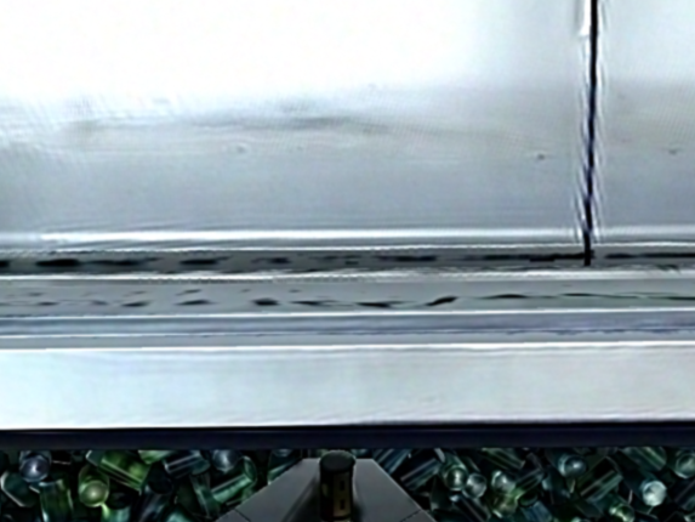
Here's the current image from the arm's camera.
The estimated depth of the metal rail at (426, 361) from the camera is 19 centimetres.
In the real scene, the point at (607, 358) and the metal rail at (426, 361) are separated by 4 centimetres, point to point.
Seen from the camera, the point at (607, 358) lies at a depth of 18 centimetres.
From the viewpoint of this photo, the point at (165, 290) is 22 centimetres away.
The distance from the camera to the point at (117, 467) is 23 centimetres.
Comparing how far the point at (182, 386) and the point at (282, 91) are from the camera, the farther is the point at (282, 91).
